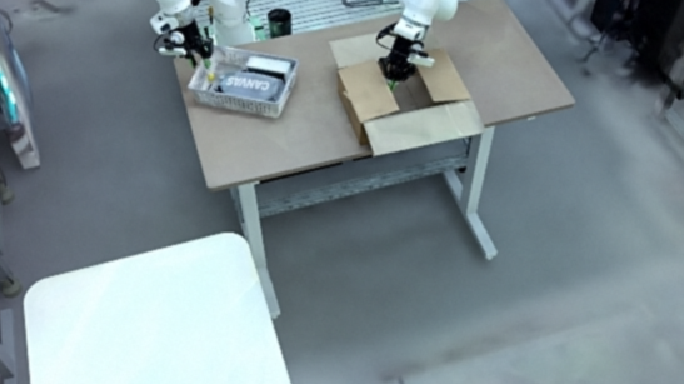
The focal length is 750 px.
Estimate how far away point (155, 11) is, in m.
4.06
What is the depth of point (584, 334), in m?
2.92
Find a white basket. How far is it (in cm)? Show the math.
Position in the image: (203, 91)
Edges: (195, 71), (291, 89)
Span in pixels = √((291 - 195)² + (89 - 71)²) = 98 px
Actual span ≈ 30.3 cm
Distance = focal length · actual span / span in pixels = 750 · 30.3 / 98 = 231.9 cm
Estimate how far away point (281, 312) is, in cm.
295.4
